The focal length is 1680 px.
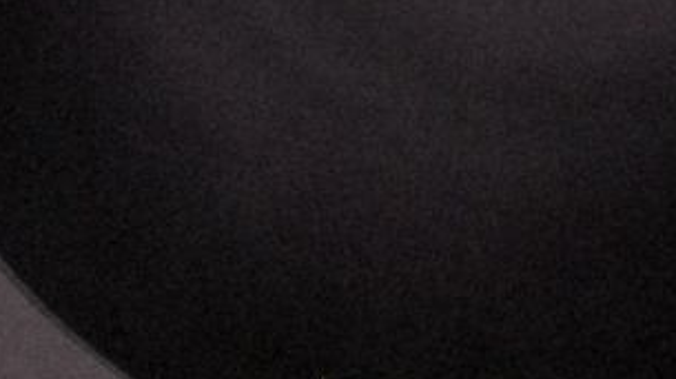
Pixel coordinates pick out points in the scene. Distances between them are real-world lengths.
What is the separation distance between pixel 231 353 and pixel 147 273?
0.73 inches

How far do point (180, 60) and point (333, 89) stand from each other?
27 mm

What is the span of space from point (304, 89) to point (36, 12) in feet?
0.169

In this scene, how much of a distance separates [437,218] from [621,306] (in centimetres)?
3.3

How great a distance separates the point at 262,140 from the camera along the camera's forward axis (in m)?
0.281

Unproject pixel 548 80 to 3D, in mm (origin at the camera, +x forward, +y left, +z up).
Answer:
(282, -35, 18)

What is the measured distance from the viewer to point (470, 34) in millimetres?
279

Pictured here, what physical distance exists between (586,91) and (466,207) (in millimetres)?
28

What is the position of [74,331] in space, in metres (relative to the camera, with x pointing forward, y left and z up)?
(0.252, 0.040, -0.021)

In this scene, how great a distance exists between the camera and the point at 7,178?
0.814ft

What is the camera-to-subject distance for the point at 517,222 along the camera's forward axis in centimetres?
28.6

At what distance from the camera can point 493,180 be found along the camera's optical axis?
287 millimetres

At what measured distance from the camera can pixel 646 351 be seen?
27.4cm

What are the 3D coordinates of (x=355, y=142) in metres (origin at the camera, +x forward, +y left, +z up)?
(0.285, -0.003, 0.008)

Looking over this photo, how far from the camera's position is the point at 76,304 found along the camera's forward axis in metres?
0.254

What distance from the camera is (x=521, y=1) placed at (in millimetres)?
273

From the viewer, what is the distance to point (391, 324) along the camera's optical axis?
28.0 cm
